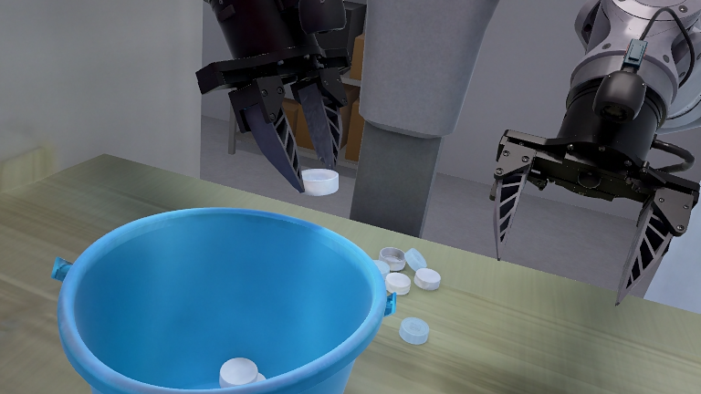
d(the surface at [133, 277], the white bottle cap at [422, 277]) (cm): 38.3
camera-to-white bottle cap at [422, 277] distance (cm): 68.8
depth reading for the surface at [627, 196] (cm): 40.1
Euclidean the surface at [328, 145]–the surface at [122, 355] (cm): 22.7
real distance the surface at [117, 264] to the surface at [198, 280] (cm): 7.8
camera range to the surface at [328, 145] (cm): 43.5
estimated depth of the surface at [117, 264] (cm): 38.9
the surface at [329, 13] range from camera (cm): 36.4
